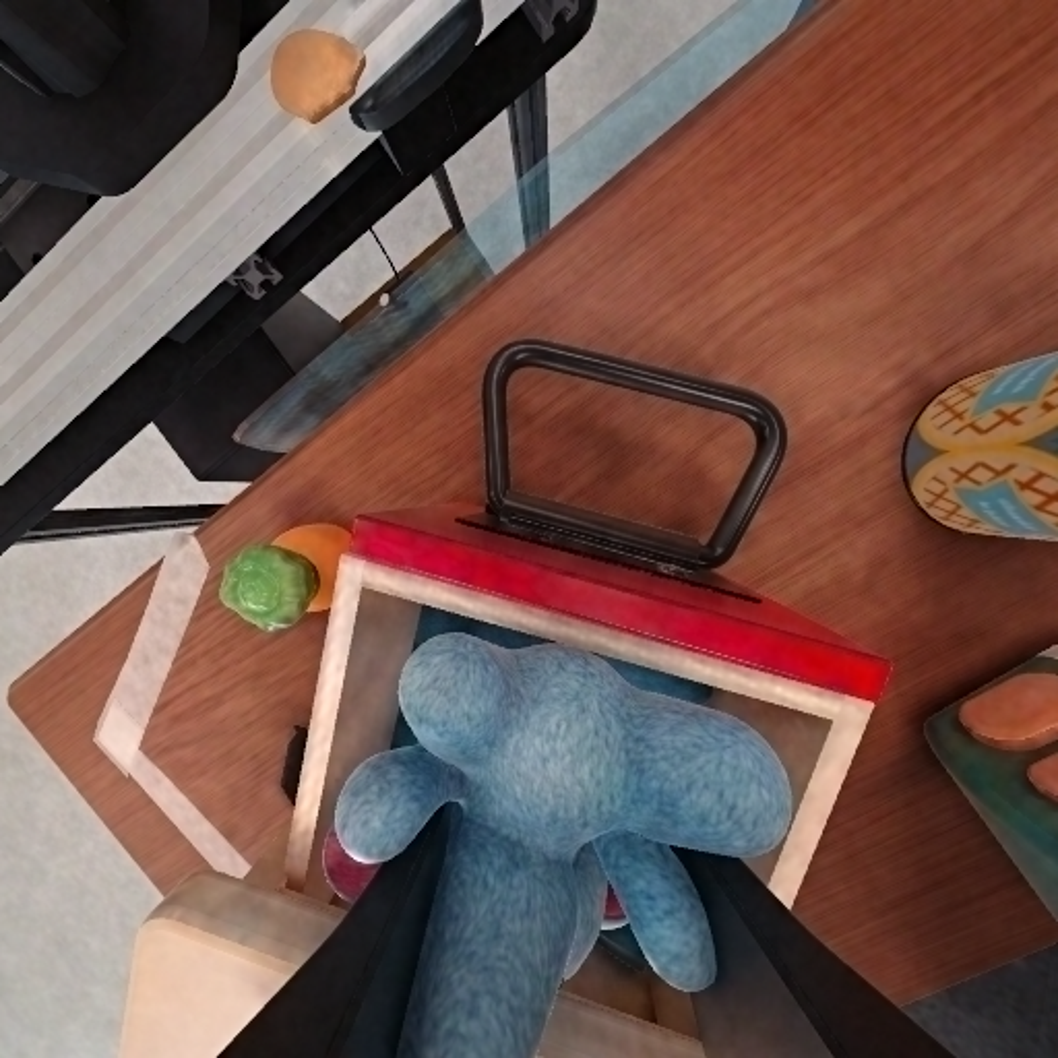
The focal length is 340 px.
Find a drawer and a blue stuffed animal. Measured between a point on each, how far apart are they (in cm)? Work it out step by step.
Drawer: pixel (658, 610), depth ≈ 6.8 cm
Blue stuffed animal: pixel (542, 837), depth ≈ 5.2 cm
Gap across the image ≈ 3.9 cm
Depth gap = 6.8 - 5.2 = 1.6 cm
Straight-line distance = √(gap across the image² + depth gap²) = √(3.9² + 1.6²) = 4.2 cm
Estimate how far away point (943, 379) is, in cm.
13.3
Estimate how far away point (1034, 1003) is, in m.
0.149
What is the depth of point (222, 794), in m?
0.182
